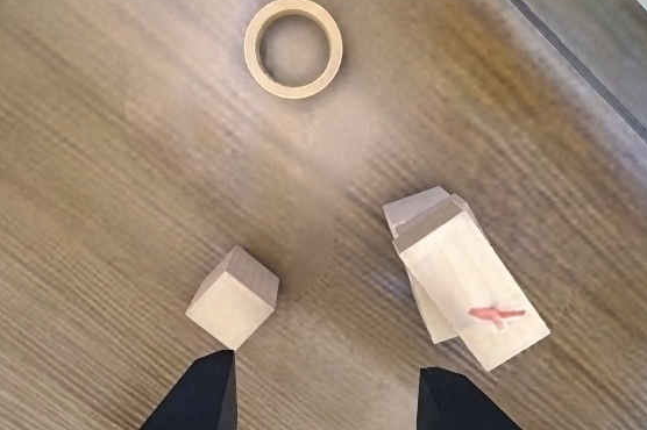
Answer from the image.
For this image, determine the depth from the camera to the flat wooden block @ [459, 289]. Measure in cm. Approximately 16.0 cm.
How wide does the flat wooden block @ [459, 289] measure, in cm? Probably around 2.8 cm.
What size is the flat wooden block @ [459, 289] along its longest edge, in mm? I make the flat wooden block @ [459, 289] about 63 mm.
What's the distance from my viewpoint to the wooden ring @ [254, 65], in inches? Estimated at 7.2 in.
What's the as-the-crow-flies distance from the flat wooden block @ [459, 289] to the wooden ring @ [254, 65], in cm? ~12.1 cm
